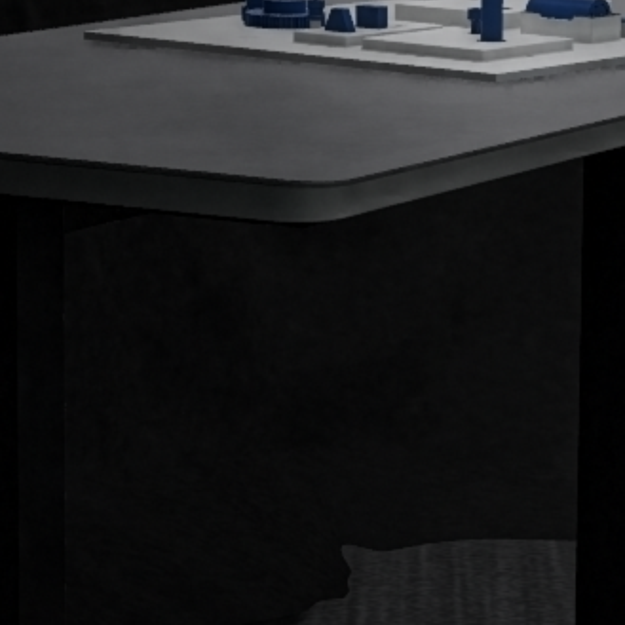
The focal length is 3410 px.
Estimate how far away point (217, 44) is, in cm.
248.5
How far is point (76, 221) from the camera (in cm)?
214.9
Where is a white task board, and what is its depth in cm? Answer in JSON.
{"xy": [432, 35], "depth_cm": 250.0}
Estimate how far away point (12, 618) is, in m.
2.115
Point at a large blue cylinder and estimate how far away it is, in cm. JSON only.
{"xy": [553, 10], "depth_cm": 256.6}
